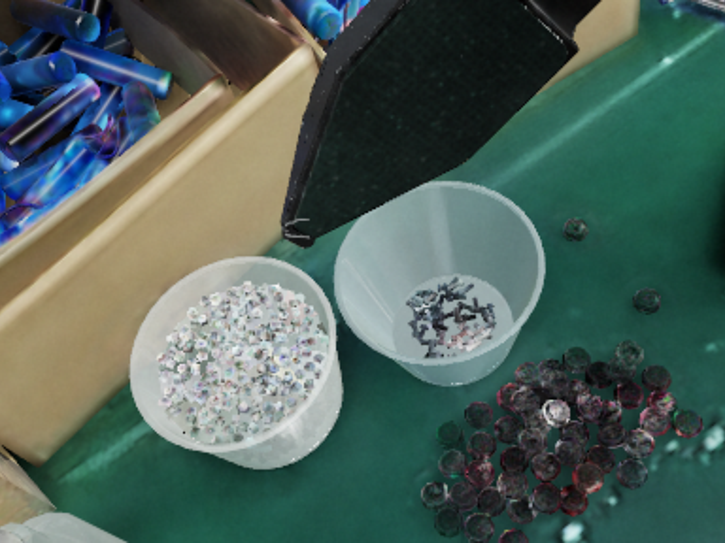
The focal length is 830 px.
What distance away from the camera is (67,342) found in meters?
0.30

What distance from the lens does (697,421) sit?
0.28 m

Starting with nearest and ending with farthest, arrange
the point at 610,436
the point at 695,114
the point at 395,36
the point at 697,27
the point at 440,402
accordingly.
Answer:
1. the point at 395,36
2. the point at 610,436
3. the point at 440,402
4. the point at 695,114
5. the point at 697,27

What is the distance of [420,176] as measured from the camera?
0.13 metres

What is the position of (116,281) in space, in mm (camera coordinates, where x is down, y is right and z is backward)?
(4, -88, -300)

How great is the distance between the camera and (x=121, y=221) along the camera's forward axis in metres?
0.29

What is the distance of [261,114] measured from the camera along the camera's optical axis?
307mm

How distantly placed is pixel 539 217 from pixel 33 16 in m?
0.25

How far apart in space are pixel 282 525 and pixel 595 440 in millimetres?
113

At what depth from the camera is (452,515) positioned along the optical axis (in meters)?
0.28

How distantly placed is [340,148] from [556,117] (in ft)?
0.82

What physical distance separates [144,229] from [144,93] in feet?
0.36

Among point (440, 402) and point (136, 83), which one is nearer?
point (440, 402)

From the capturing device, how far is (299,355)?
279mm

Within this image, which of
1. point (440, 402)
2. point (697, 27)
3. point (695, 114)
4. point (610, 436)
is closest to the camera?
point (610, 436)

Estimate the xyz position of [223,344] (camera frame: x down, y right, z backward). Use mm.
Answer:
(25, -48, -291)

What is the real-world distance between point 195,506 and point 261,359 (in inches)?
2.46

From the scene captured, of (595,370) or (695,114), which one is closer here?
(595,370)

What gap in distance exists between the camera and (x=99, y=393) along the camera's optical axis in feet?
1.06

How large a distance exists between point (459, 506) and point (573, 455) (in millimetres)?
42

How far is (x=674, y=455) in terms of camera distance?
0.28 meters

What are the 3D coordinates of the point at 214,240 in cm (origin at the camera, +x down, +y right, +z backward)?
(-1.2, -5.7, -32.4)

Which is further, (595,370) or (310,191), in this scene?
(595,370)
